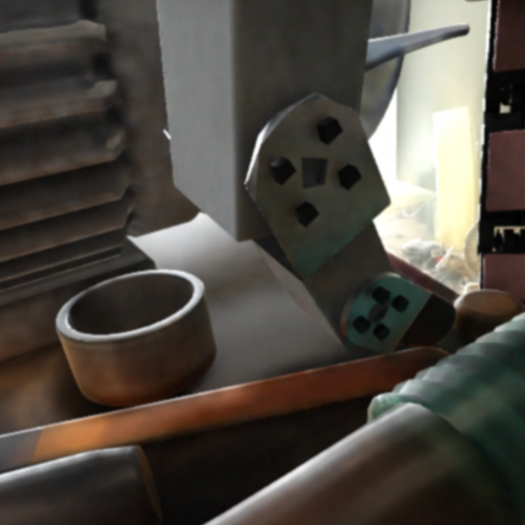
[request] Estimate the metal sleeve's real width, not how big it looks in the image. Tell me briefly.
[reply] The metal sleeve has a width of 4.5 cm.
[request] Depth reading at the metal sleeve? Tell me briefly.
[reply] The distance from the camera to the metal sleeve is 18.0 cm.
